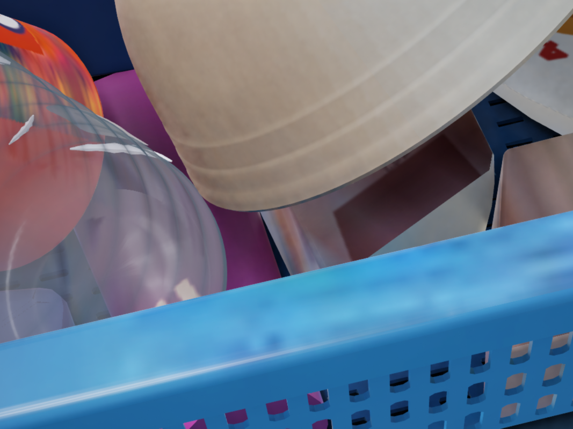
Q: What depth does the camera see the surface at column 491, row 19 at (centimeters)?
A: 29.6
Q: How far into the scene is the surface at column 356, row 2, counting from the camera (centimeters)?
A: 29.6
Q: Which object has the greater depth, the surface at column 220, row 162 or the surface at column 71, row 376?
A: surface at column 220, row 162
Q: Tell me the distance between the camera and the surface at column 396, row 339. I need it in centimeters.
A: 26.6
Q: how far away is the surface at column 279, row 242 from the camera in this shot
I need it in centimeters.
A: 40.0
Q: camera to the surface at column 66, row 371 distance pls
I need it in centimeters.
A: 26.6
